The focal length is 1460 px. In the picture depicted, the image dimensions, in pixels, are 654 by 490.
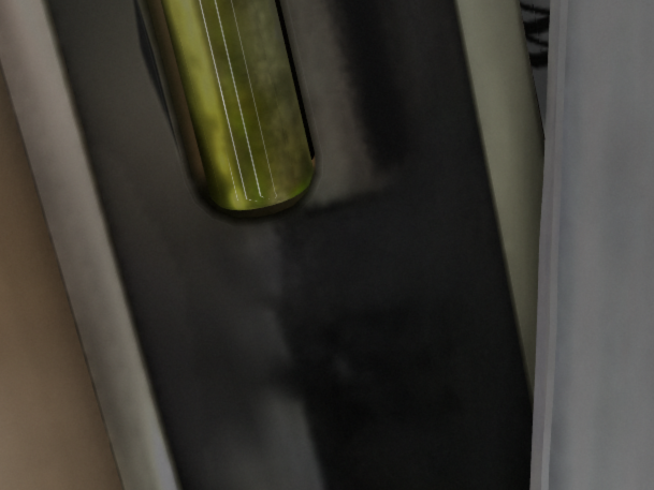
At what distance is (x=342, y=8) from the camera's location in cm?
11.8

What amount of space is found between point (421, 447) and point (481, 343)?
0.037ft

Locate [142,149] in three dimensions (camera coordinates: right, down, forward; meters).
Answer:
(-0.015, -0.008, 0.122)

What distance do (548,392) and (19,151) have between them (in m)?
0.056

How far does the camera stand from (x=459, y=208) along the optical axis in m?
0.123

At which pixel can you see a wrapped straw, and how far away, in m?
(599, 443), 0.114 m

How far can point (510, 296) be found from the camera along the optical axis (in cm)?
12.4

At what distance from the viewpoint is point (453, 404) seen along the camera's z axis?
5.05 inches

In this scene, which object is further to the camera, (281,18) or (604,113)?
(281,18)

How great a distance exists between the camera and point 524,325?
0.125 meters

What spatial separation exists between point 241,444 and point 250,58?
0.035 meters

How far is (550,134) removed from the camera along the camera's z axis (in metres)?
0.114

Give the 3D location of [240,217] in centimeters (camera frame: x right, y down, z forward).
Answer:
(-0.7, -0.2, 12.5)

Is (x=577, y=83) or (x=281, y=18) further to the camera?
(x=281, y=18)

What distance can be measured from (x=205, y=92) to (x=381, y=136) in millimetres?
15

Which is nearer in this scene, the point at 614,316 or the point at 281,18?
the point at 614,316

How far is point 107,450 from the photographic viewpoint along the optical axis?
0.147 metres

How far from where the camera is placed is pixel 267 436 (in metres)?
0.130
